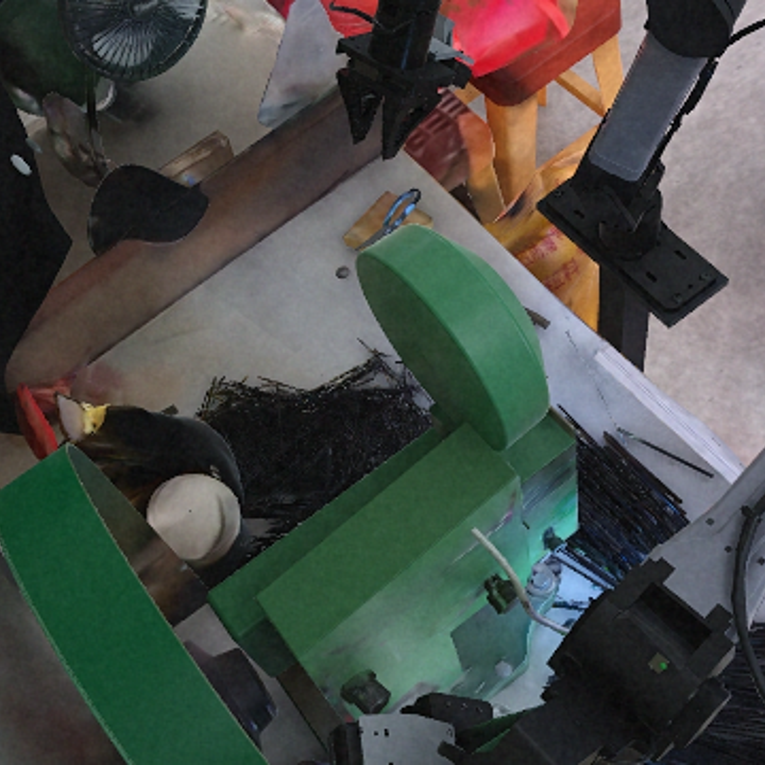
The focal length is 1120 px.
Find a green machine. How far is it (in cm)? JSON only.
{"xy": [409, 530], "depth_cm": 73.5}
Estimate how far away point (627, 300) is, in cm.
126.5
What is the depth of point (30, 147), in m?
0.993
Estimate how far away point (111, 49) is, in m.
1.166
